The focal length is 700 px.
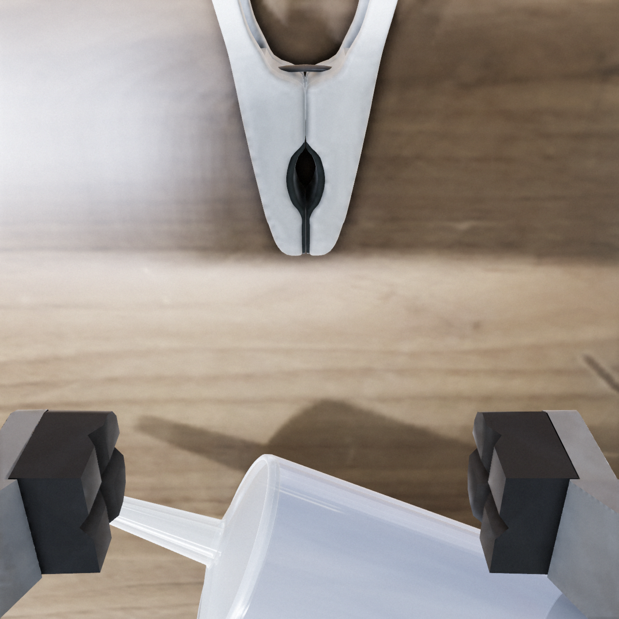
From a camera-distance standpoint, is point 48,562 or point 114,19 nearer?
point 48,562

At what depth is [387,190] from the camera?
0.149 metres

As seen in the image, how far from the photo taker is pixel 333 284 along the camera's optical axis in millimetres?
159

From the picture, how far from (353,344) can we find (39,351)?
2.95 inches

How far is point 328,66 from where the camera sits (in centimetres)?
12.8

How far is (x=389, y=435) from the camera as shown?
18.0 cm

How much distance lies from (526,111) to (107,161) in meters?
0.086

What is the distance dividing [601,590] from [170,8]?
0.392 feet

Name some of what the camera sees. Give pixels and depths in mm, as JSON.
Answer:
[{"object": "white clothespin", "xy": [271, 95], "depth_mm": 124}]

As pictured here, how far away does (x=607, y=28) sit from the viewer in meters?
0.134

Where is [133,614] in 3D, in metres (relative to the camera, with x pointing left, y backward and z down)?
(0.053, -0.212, 0.092)

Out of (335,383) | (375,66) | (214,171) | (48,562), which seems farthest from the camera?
(335,383)

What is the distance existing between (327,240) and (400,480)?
79 millimetres

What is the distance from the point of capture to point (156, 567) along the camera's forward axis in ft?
0.664

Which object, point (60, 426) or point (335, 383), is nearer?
point (60, 426)

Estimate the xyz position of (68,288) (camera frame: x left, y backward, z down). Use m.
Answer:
(0.055, -0.159, -0.005)

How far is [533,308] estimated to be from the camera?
0.533 ft

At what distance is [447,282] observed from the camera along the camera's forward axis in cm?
15.9
